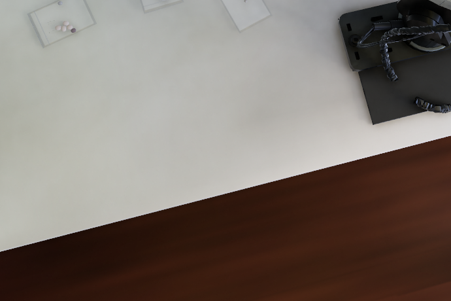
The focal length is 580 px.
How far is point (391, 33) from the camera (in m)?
0.59
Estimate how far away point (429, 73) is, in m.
0.69
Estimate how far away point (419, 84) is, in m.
0.68
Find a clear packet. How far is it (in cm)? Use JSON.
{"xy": [50, 28], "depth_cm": 67.0}
